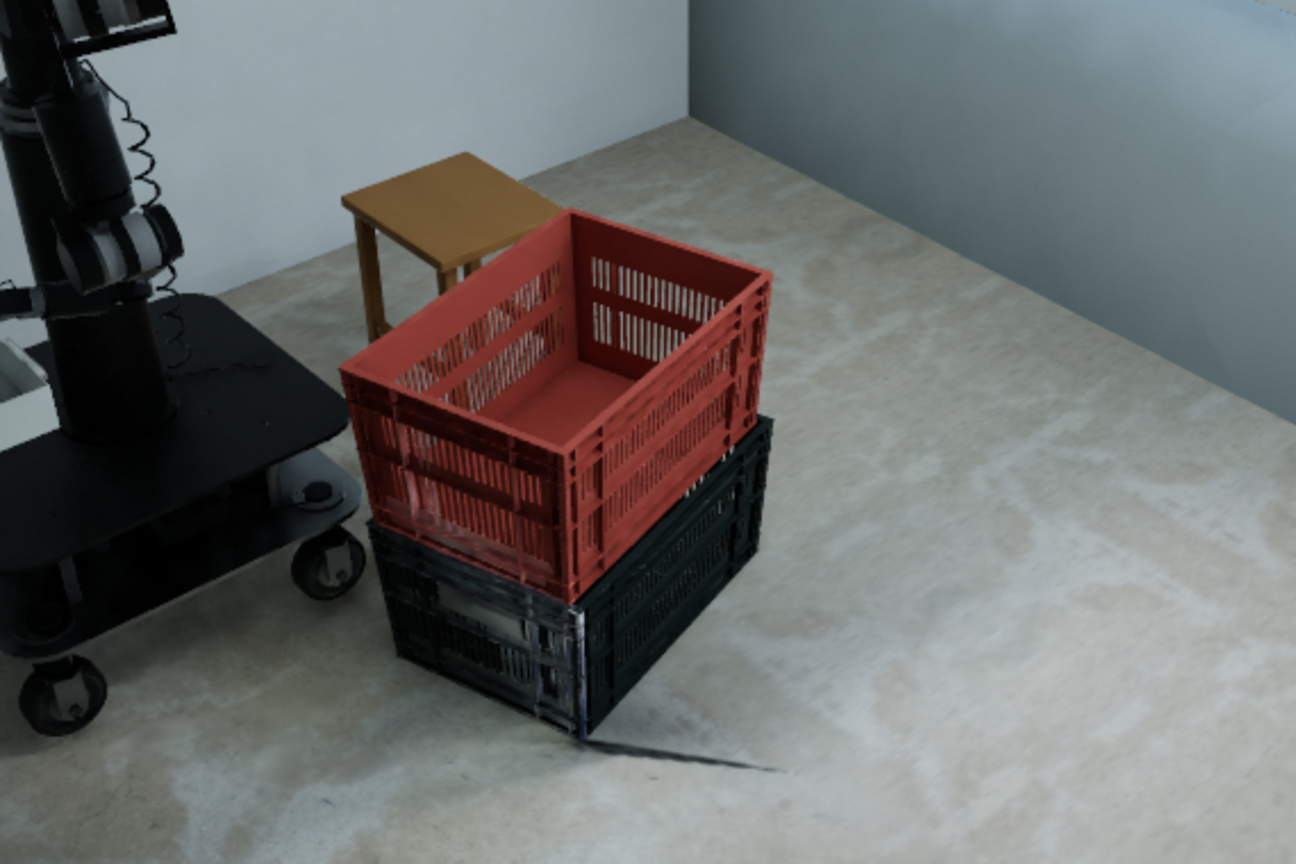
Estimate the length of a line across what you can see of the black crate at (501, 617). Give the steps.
True span ~ 66.9 cm
Edges: (396, 651), (754, 554)
Apparent span = sqrt((754 - 396)**2 + (651 - 554)**2) = 371 px
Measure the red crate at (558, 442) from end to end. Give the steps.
True span ~ 68.4 cm
Edges: (404, 535), (698, 248)
Apparent span = sqrt((698 - 404)**2 + (535 - 248)**2) = 411 px
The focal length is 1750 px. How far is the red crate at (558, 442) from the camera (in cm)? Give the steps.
Distance = focal length * true span / apparent span = 1750 * 68.4 / 411 = 291.2 cm
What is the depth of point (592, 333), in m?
3.17
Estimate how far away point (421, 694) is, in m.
2.92
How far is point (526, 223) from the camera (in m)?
3.32
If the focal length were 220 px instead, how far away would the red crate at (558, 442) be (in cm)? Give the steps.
Distance = focal length * true span / apparent span = 220 * 68.4 / 411 = 36.6 cm
